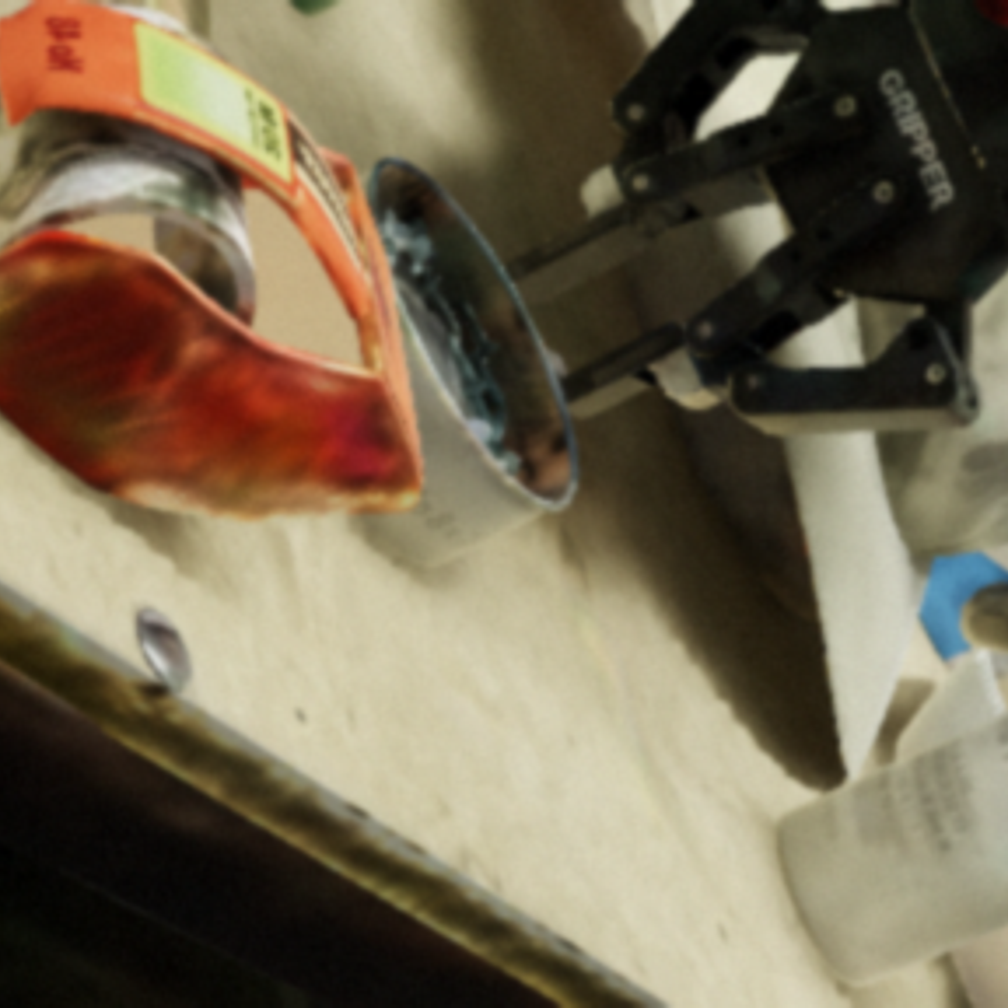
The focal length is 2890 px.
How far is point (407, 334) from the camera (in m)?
0.592
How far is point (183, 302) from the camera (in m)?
0.477
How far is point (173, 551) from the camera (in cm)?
52.4
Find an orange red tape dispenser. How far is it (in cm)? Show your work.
Pixel: (152, 330)
Edges: (178, 21), (178, 510)
Span in pixels = 510 - 21 = 489 px
Physical span ≈ 8.5 cm
Depth = focal length · physical span / span in pixels = 2890 · 8.5 / 489 = 50.2 cm
